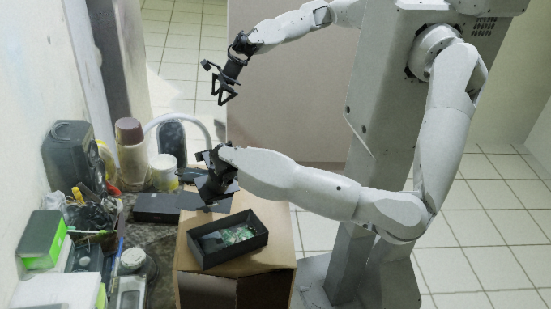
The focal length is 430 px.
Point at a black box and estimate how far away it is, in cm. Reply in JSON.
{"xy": [229, 222], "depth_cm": 114.4}
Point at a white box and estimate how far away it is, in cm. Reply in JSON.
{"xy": [57, 291], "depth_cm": 113.6}
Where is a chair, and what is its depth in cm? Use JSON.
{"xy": [176, 129], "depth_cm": 180.2}
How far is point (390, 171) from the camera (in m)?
1.474
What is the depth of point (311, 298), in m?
2.031
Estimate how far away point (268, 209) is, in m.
1.246
